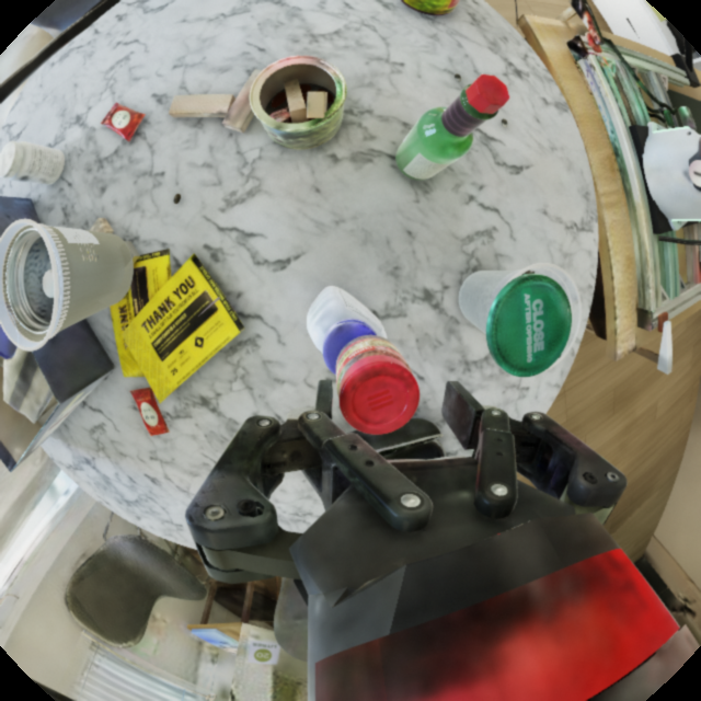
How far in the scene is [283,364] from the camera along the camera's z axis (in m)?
0.36

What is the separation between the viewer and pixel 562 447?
9.9 cm

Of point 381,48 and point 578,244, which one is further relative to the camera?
point 578,244

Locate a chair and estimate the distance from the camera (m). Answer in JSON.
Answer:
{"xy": [108, 607], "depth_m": 0.747}

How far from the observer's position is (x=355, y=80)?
0.26 meters

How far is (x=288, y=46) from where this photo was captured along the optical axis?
238mm

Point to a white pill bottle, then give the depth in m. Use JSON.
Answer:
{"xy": [48, 164], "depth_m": 0.219}

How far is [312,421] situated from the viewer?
0.12 metres

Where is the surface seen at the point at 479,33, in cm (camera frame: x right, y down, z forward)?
(16.6, -40.9, 23.4)

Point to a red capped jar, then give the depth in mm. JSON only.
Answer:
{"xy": [360, 351], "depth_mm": 180}

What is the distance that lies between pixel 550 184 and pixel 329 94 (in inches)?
11.22

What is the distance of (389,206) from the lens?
30.9 centimetres

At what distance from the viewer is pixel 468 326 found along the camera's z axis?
35.5cm

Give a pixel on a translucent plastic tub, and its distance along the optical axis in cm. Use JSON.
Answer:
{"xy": [79, 257], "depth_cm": 19.4}

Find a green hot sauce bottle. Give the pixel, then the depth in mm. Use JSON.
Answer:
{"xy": [431, 141], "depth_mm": 201}

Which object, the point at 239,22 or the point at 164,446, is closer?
the point at 239,22

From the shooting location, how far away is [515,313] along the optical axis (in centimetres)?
21.9

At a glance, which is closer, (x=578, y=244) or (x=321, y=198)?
(x=321, y=198)

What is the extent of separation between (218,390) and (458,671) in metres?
0.38

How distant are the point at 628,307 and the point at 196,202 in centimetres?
66.1

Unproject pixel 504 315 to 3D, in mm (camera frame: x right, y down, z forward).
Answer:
(117, -26, 219)

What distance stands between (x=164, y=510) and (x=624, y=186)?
93.0cm

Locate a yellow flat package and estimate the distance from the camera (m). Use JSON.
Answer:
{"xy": [171, 349], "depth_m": 0.324}
